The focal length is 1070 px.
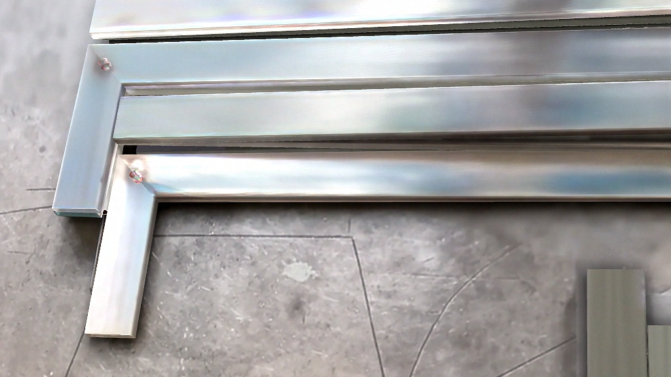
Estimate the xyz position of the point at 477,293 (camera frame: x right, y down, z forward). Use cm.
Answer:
(10.2, 7.6, 77.3)

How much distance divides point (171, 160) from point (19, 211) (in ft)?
0.456

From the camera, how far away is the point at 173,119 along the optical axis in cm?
85.6

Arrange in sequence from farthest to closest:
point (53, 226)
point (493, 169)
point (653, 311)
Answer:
point (53, 226) → point (493, 169) → point (653, 311)

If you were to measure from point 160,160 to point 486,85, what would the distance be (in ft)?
0.878

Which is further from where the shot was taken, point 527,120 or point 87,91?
point 87,91

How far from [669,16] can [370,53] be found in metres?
0.226

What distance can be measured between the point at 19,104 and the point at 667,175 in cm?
54.4

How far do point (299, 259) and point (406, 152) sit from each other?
11.5cm

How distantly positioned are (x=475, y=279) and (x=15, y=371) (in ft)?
1.189

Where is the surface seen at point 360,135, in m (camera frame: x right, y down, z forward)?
(0.019, -0.040, 0.814)

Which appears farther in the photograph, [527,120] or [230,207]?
[230,207]

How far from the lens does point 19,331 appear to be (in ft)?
2.780

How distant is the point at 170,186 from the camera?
85.6cm

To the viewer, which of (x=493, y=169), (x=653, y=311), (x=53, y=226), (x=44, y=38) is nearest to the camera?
(x=653, y=311)

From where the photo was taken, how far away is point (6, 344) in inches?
33.28

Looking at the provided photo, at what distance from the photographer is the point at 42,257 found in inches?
34.23

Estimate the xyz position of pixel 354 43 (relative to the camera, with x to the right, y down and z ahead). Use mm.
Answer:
(15, -114, 845)

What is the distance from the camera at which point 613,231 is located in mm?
768

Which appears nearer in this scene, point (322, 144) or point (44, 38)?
point (322, 144)

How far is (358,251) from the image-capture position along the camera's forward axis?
0.807 m

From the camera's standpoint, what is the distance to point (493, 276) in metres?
0.775

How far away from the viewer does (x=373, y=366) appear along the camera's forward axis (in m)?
0.769
